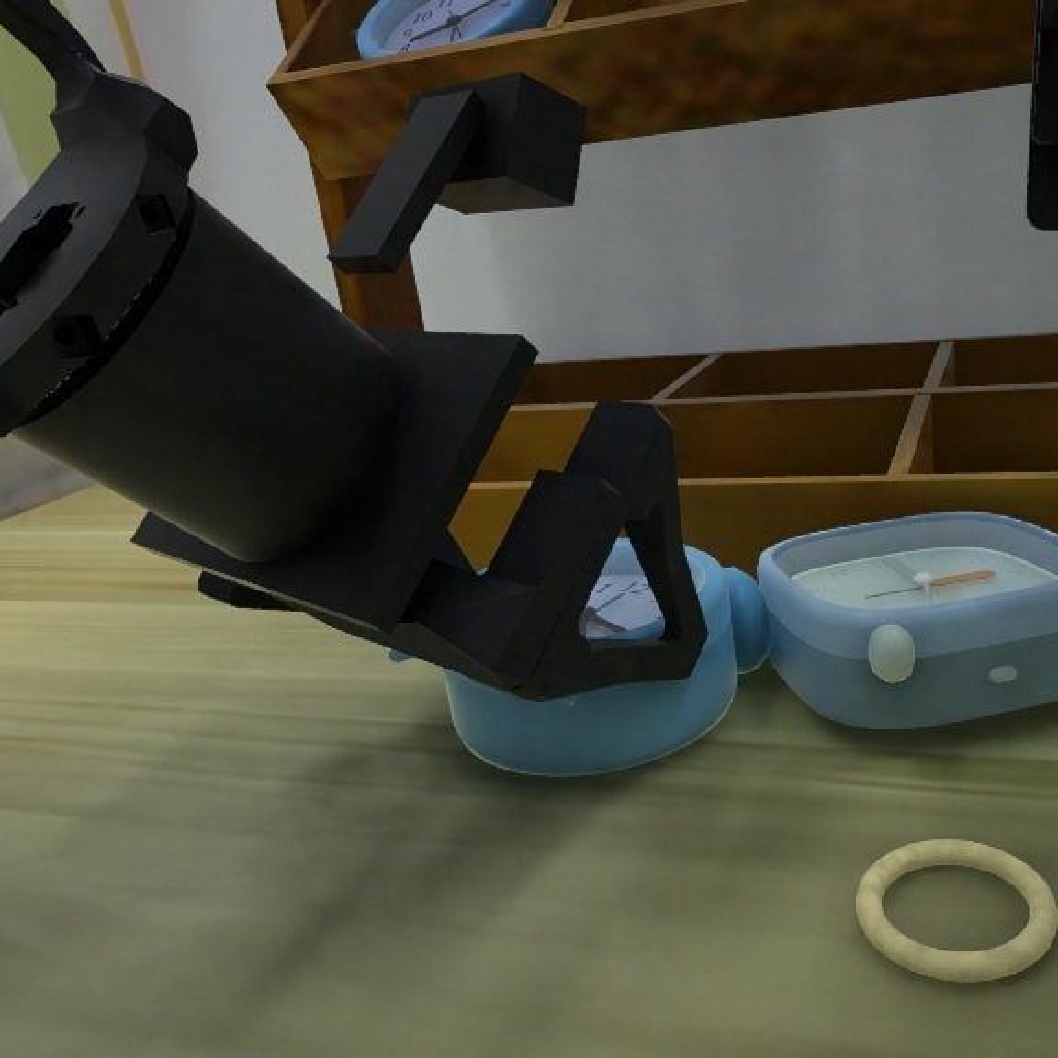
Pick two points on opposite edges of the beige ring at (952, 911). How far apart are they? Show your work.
Actual span ≈ 4.0 cm
Edge pixels: (855, 911), (1057, 911)
Span in the image = 1057 - 855 = 202 px
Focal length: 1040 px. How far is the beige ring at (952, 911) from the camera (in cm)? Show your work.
Distance from the camera = focal length * actual span / span in the image = 1040 * 4.0 / 202 = 20.6 cm
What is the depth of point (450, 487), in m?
0.203
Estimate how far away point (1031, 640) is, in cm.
27.1
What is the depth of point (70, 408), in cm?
17.9
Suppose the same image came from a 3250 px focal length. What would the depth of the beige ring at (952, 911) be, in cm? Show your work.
Distance from the camera = focal length * actual span / span in the image = 3250 * 4.0 / 202 = 64.4 cm
